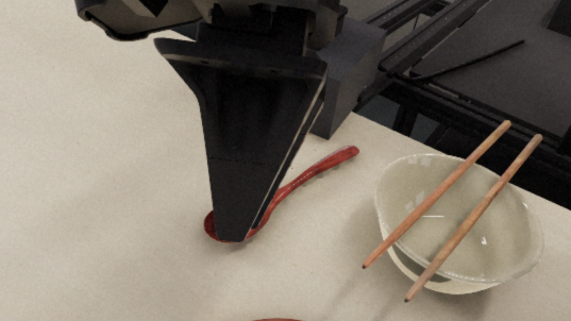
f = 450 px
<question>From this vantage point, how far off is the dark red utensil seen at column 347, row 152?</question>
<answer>43.5 cm, roughly.</answer>
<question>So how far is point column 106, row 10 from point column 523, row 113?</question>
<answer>Roughly 54.7 cm in a straight line.</answer>
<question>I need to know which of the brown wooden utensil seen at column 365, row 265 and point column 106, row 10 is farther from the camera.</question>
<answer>That's the brown wooden utensil seen at column 365, row 265.</answer>
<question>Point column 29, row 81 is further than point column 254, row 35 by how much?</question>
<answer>That's about 33.3 cm.</answer>
